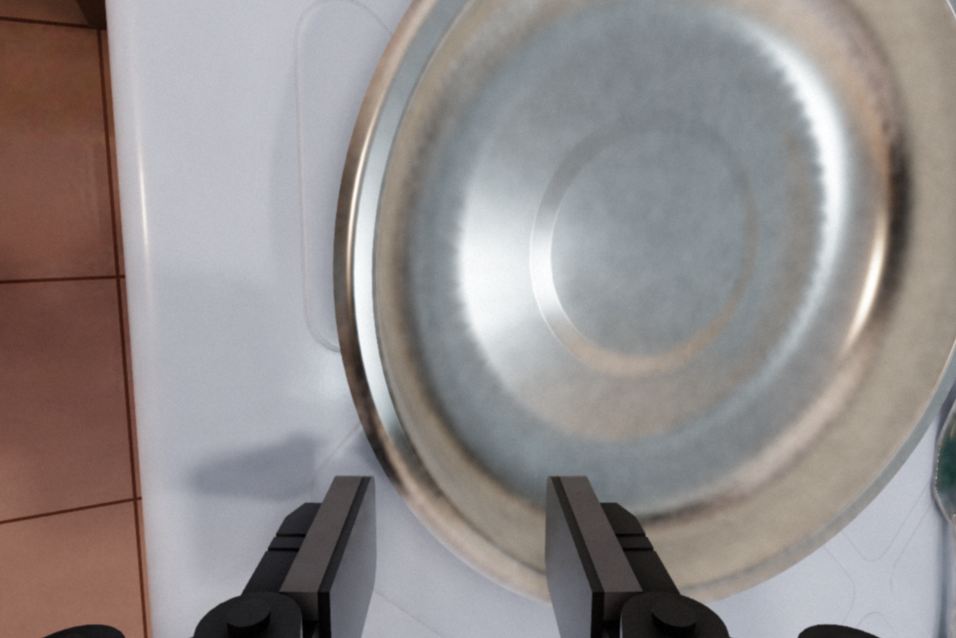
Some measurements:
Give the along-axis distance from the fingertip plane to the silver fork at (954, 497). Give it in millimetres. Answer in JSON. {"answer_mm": 124}
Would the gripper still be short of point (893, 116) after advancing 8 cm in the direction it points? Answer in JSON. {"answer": false}
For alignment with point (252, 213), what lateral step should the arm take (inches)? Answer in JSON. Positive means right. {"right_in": -1.7}
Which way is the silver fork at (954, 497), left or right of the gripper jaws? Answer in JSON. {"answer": "right"}
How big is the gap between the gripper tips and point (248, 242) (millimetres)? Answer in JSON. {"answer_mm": 72}
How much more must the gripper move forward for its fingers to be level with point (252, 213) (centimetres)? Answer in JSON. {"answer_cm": 2.4}
